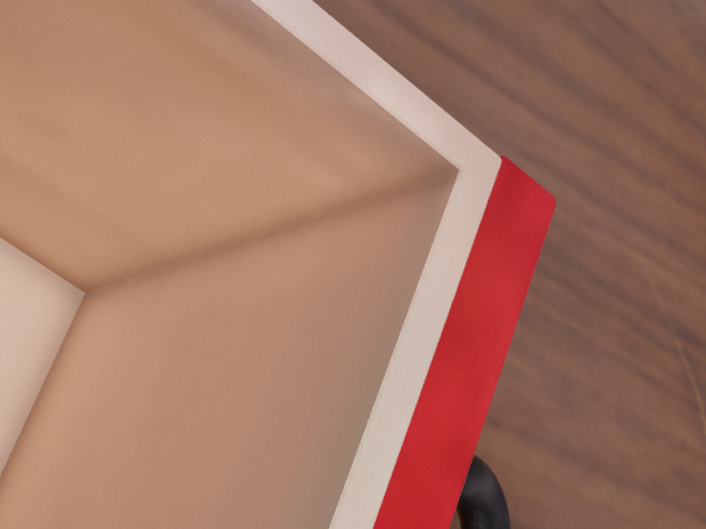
The difference in camera distance, the spot at pixel (587, 84) minus the spot at pixel (96, 515), is five inches.
A string stretched from the spot at pixel (569, 148) to the spot at pixel (274, 83) would measure six inches.
The scene depth at the spot at pixel (569, 148) is twelve inches.
The range from the camera to the spot at pixel (274, 83) is seven inches.
The spot at pixel (452, 159) and the spot at pixel (518, 499) sit about five inches from each other.
The spot at pixel (452, 159) lies at roughly seven inches from the camera.
